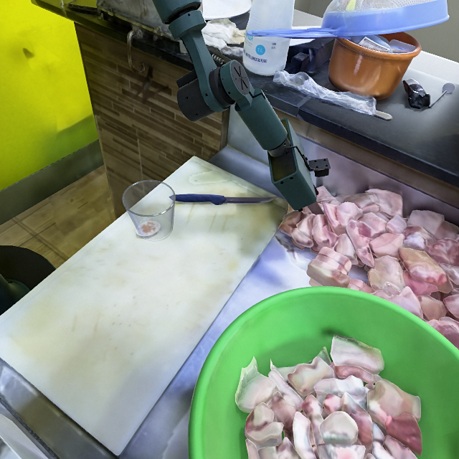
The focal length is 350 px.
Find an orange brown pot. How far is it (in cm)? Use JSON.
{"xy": [361, 74], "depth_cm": 59.5}
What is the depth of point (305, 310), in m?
0.44
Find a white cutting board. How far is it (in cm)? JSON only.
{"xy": [124, 355], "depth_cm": 48.7}
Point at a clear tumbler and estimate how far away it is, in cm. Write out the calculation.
Position in the image: (160, 196)
Opposite edges: (148, 180), (148, 240)
Span in the image = 240 - 180 = 60 px
Actual span ≈ 10.5 cm
Distance from the camera = focal length * actual span / span in the image = 350 * 10.5 / 60 = 61.2 cm
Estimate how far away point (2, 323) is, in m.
0.50
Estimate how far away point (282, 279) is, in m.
0.61
